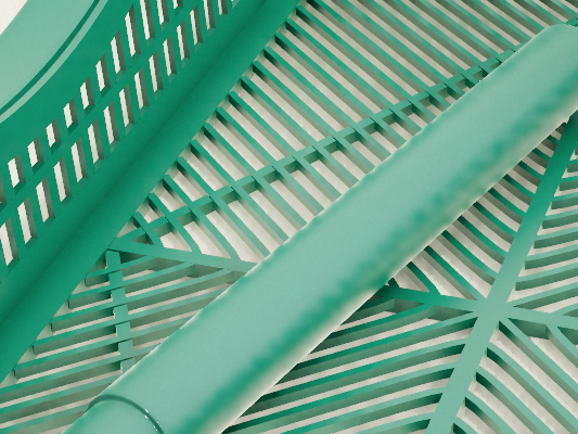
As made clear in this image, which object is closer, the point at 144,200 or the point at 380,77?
the point at 144,200

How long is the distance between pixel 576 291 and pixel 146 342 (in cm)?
9.4

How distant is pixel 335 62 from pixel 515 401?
0.514ft

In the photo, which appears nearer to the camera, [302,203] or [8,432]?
[8,432]

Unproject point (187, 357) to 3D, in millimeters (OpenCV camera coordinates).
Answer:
(-19, 26, 381)

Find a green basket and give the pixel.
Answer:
(221,65)

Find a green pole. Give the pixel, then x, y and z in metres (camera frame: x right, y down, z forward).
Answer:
[519, 102], at (0.054, -0.027, 0.473)

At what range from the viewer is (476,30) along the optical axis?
0.56 m

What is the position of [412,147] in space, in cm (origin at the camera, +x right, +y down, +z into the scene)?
(2.7, -1.6, 45.1)

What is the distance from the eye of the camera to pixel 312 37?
551 millimetres

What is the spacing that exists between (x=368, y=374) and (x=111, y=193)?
9.3cm

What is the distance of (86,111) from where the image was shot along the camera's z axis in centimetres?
46.7

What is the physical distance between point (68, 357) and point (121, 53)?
91mm

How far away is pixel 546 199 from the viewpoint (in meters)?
0.47

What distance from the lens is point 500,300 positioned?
0.44 meters

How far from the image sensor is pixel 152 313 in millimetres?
435

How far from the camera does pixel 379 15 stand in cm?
56.6

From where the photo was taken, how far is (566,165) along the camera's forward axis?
488mm

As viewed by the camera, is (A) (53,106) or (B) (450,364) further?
(A) (53,106)
